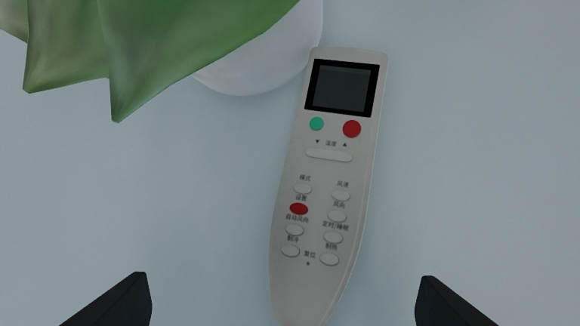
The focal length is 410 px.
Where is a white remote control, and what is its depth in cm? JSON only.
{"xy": [310, 235], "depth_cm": 17.7}
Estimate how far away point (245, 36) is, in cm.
9.8
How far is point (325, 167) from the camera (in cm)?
18.2
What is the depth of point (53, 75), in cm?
10.5
